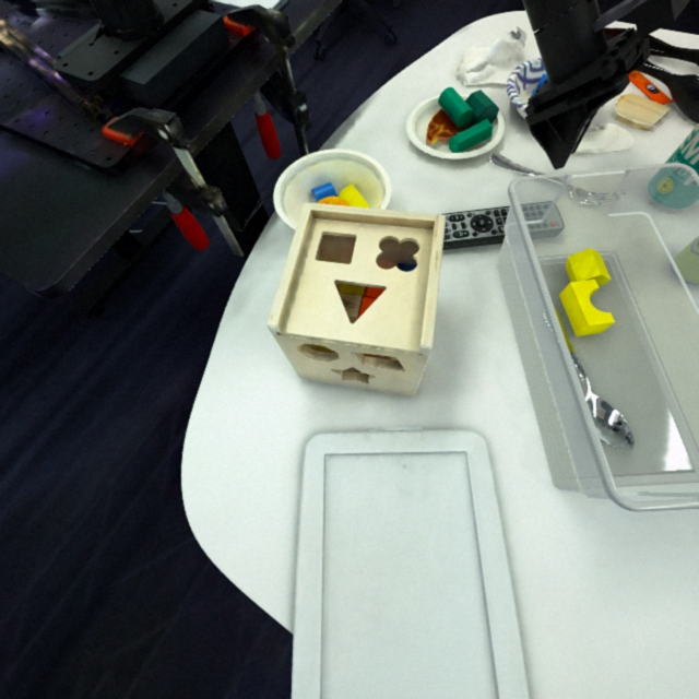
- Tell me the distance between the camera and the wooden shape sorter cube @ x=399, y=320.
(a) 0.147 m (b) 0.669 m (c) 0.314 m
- c
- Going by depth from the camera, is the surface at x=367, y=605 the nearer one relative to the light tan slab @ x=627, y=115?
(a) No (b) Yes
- b
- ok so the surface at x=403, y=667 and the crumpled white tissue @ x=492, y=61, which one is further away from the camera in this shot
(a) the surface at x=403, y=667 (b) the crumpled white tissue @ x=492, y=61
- b
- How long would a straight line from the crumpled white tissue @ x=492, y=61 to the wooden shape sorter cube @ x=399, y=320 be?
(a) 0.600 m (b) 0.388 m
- a
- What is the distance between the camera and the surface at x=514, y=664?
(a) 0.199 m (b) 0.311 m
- b
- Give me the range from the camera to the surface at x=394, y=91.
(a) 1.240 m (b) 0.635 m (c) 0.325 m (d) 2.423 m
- b
